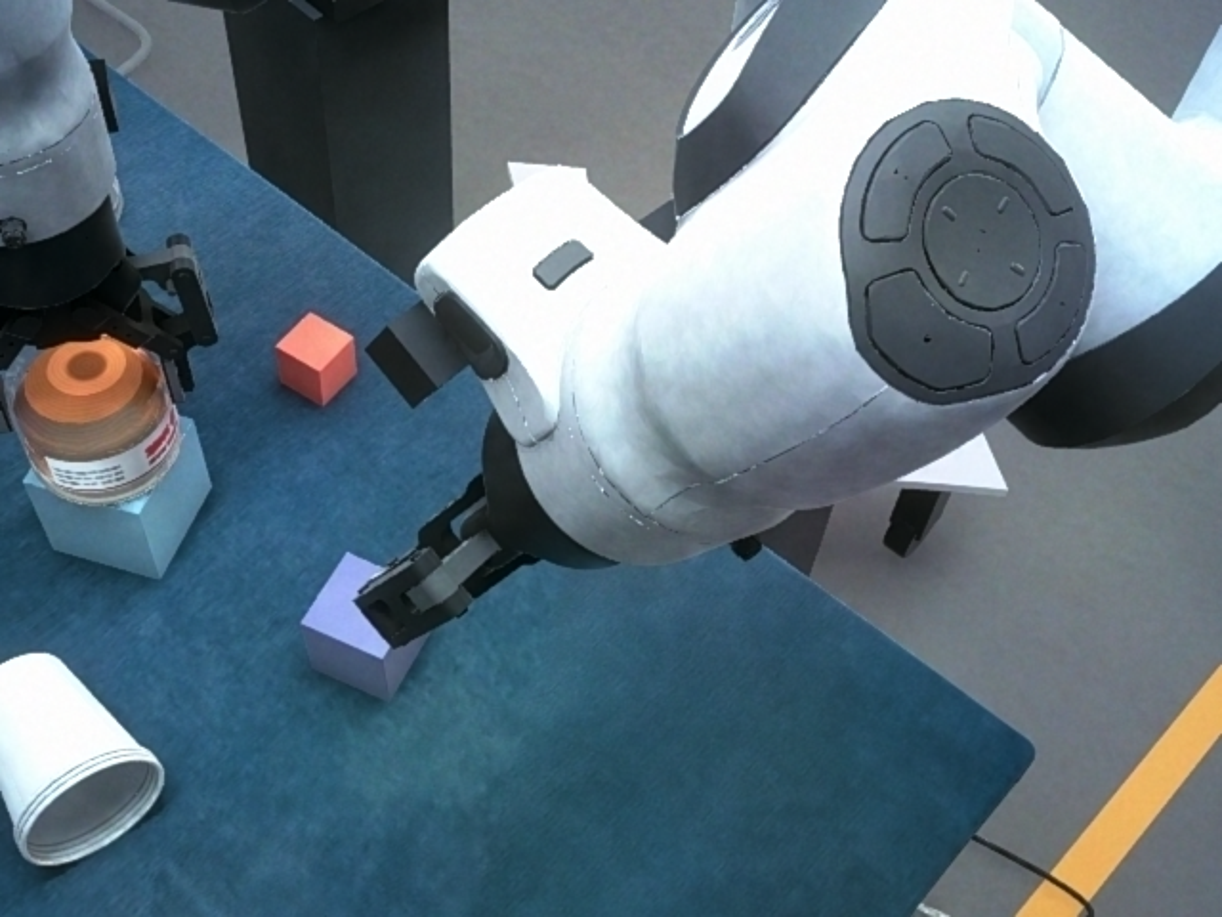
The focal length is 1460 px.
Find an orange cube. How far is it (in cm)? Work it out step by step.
Location: (310, 344)
Opposite edges: (289, 385), (343, 331)
Size in the image = √((343 − 289)² + (385 − 331)²) = 76 px
Real size ≈ 5.0 cm
Depth = focal length × real size ÷ size in the image = 1460 × 5.0 ÷ 76 = 96.1 cm
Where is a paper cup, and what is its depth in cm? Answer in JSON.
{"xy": [58, 818], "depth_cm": 75.3}
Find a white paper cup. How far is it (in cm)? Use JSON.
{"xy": [46, 723], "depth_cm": 72.6}
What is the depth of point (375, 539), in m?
0.874
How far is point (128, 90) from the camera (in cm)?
109.8
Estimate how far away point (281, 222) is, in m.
1.027
